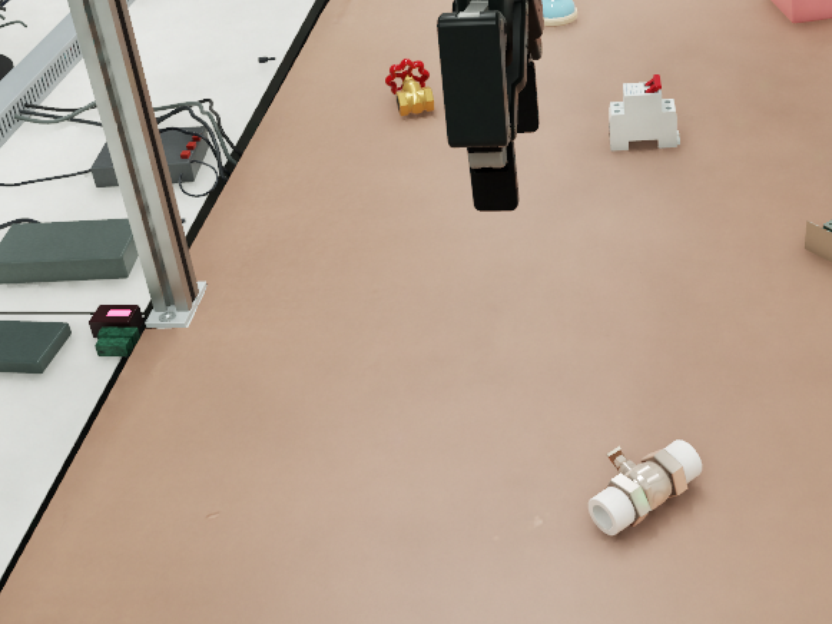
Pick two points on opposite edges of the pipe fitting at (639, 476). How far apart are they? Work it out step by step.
Real size: about 10.2 cm
Endpoints: (589, 512), (687, 443)
Size in the image = sqrt((687 - 589)^2 + (512 - 443)^2) = 120 px
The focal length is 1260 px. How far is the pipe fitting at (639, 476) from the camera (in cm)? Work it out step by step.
Distance = focal length * real size / size in the image = 1260 * 10.2 / 120 = 107.1 cm
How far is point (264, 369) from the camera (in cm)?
124.8
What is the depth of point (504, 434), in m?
1.137
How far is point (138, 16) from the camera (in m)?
2.116
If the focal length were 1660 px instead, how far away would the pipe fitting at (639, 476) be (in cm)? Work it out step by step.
Distance = focal length * real size / size in the image = 1660 * 10.2 / 120 = 141.1 cm
